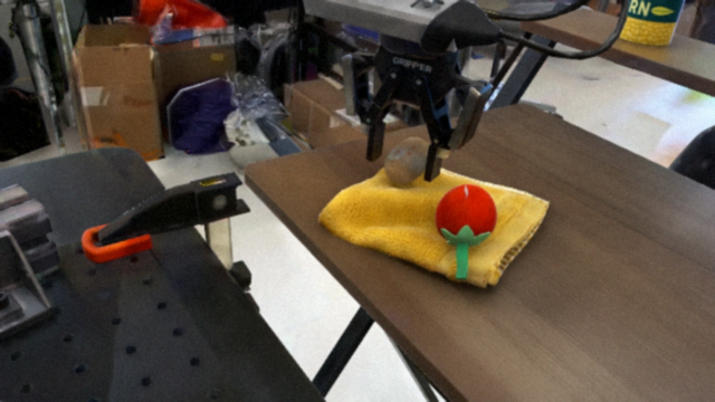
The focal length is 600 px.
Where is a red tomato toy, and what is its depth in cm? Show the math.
Pixel: (466, 225)
Edge pixels: (435, 214), (483, 241)
Apparent size = sqrt((483 - 435)^2 + (241 - 214)^2) = 55 px
Real size ≈ 4.6 cm
Distance from the camera = focal length * real size / apparent size = 600 * 4.6 / 55 = 50.2 cm
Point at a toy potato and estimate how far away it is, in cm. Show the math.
Pixel: (406, 169)
Edge pixels: (402, 183), (409, 138)
Apparent size = sqrt((409 - 402)^2 + (183 - 138)^2) = 46 px
Real size ≈ 4.6 cm
Distance from the camera = focal length * real size / apparent size = 600 * 4.6 / 46 = 60.0 cm
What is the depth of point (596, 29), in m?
0.76
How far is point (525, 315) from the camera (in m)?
0.48
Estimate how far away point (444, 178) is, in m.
0.63
